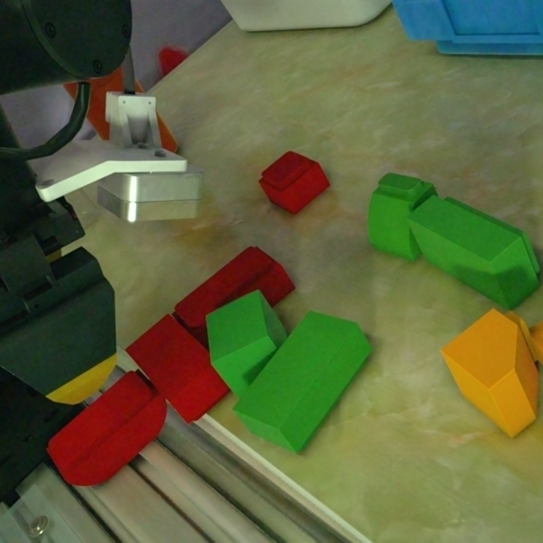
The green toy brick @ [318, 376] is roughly 3.8 centimetres across.
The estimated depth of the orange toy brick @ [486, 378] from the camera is 30.4 centimetres.
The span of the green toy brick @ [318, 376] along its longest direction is 6.9 centimetres.
